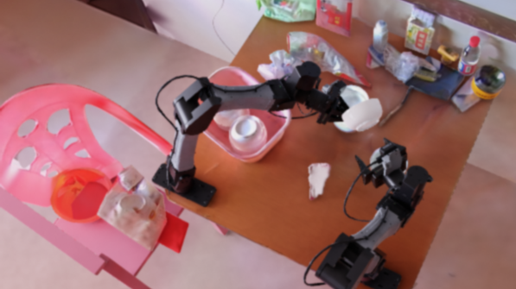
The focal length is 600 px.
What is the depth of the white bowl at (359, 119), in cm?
163.5
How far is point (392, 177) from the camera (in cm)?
158.2
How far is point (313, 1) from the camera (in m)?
2.066
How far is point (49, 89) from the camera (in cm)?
198.8
